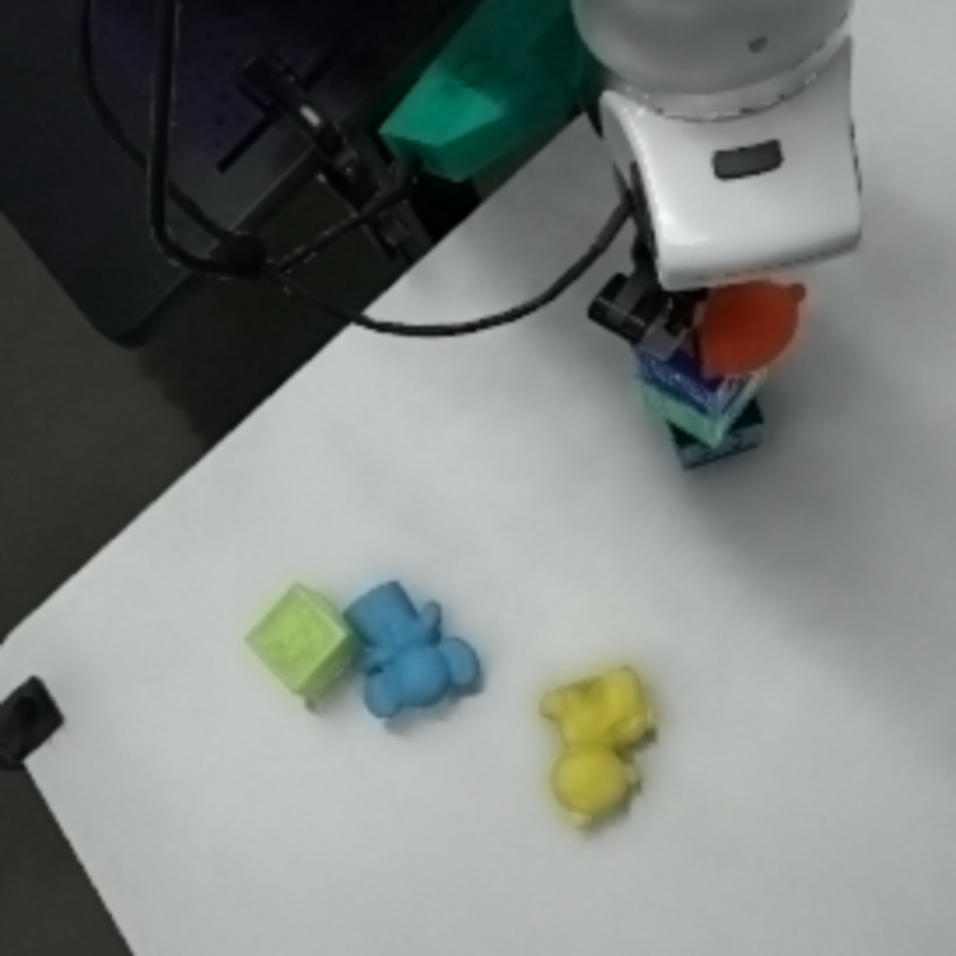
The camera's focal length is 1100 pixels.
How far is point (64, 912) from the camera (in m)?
1.61
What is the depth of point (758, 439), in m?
0.71
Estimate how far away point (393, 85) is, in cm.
76.7
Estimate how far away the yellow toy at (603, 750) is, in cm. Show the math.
Actual size ~ 7.3 cm
Edge pixels: (578, 683), (621, 798)
Apparent size = sqrt((621 - 578)**2 + (798 - 683)**2) = 123 px
Depth = focal length * actual size / apparent size = 1100 * 7.3 / 123 = 65.3 cm
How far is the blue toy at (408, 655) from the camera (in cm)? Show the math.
Actual size ~ 8.8 cm
Edge pixels: (375, 589), (434, 707)
Apparent size = sqrt((434 - 375)**2 + (707 - 589)**2) = 132 px
Depth = focal length * actual size / apparent size = 1100 * 8.8 / 132 = 73.3 cm
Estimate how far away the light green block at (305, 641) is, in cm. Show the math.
Actual size ~ 7.1 cm
Edge pixels: (273, 609), (342, 678)
Apparent size = sqrt((342 - 273)**2 + (678 - 609)**2) = 98 px
Depth = focal length * actual size / apparent size = 1100 * 7.1 / 98 = 79.7 cm
